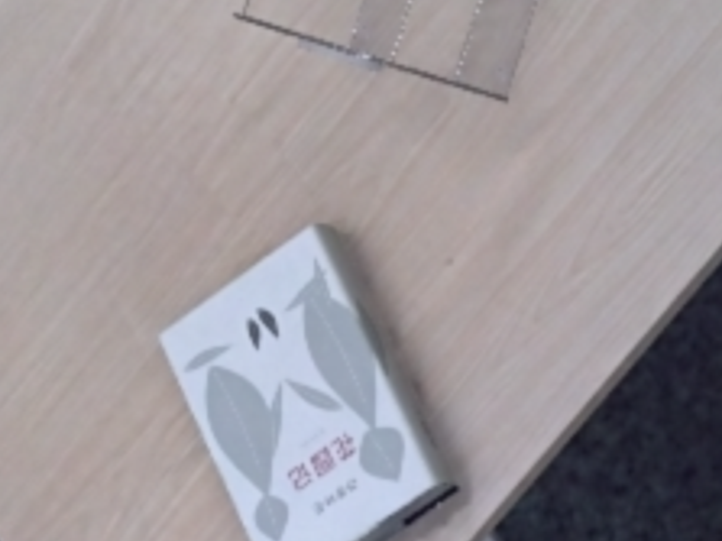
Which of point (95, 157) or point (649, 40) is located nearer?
point (649, 40)

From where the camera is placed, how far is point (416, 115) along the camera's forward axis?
2.603 meters

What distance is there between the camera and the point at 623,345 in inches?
97.98

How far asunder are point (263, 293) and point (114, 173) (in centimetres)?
19.5

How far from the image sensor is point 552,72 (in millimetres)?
2546

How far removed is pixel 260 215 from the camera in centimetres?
266.5

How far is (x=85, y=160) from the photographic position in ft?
9.050

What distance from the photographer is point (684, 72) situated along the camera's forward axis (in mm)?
2489

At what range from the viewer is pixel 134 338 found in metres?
2.713

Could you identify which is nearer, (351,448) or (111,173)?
(351,448)

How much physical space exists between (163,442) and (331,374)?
17.7cm

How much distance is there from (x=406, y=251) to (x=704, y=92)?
249 millimetres

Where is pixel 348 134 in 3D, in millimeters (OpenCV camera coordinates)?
(-9, -95, 2632)

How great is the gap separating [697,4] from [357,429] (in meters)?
0.368

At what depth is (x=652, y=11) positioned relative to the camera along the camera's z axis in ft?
8.231

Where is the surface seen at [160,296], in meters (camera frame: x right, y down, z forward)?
(-0.145, 0.019, 2.705)
